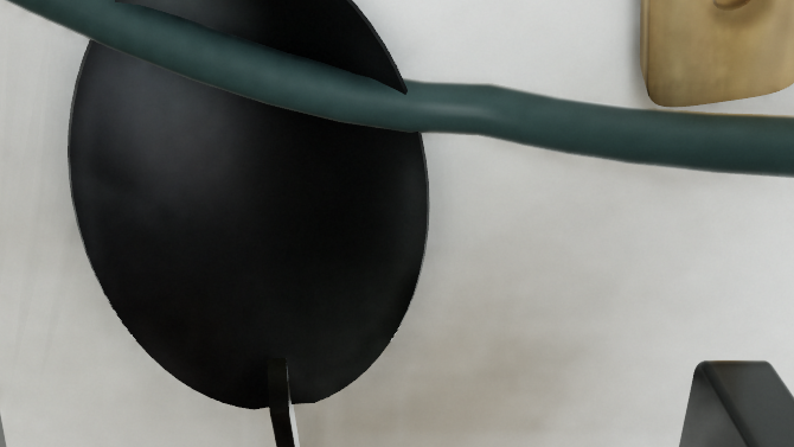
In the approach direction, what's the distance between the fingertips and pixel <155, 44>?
Around 68 millimeters to go.
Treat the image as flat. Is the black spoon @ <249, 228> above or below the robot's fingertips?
In the image, the black spoon @ <249, 228> is above the robot's fingertips.
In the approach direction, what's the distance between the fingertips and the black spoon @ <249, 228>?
Around 89 millimeters to go.
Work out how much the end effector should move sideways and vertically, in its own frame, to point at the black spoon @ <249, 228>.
It's 16 millimeters left and 19 millimeters down.
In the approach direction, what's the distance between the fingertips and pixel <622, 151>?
Around 61 millimeters to go.
